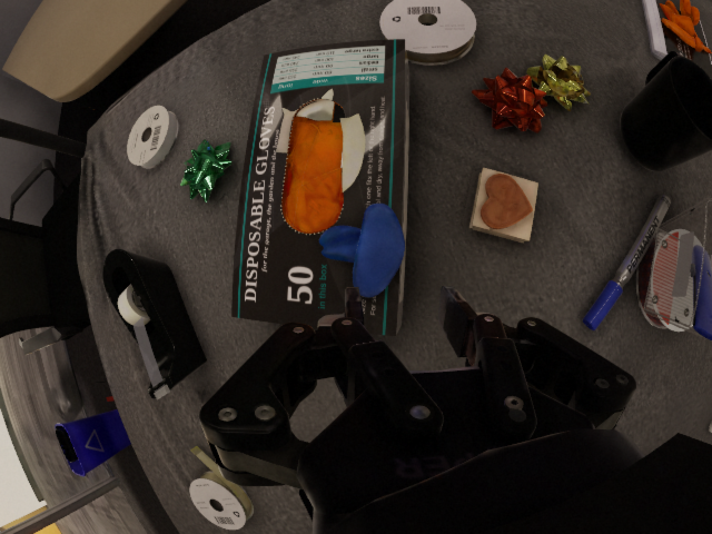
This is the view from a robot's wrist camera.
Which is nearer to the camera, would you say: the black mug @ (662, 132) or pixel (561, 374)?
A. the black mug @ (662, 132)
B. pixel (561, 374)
B. pixel (561, 374)
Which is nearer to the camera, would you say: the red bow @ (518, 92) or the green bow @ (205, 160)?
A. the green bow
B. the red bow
B. the red bow
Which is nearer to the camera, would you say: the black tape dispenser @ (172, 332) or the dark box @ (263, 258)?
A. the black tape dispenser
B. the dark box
B. the dark box
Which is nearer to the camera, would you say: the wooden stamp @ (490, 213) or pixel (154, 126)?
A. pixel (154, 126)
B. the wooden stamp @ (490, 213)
B. the wooden stamp @ (490, 213)
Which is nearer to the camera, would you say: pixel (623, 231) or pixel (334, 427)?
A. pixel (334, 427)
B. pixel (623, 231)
A. pixel (334, 427)
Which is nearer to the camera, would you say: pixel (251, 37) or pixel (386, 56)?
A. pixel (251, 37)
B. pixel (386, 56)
B. pixel (386, 56)
